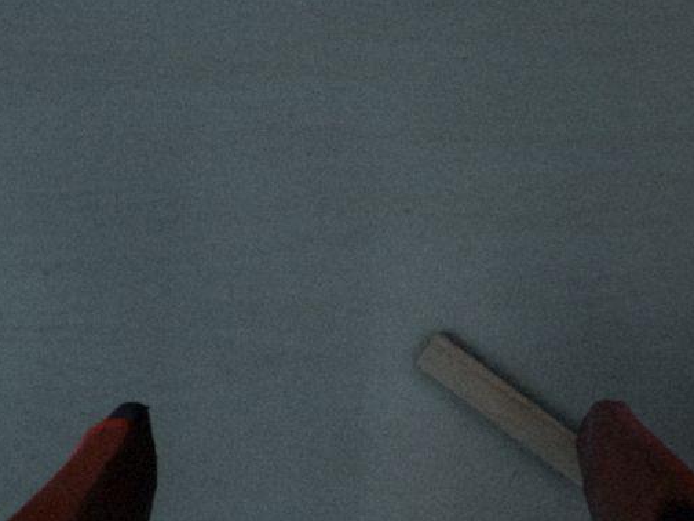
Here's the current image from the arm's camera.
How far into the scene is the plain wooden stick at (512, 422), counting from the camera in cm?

About 29.8cm

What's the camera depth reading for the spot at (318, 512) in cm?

About 29.3cm

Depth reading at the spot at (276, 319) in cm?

About 30.0cm

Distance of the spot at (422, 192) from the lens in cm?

About 31.2cm

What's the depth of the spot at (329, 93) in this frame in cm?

About 31.2cm

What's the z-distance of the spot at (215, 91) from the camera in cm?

About 30.8cm

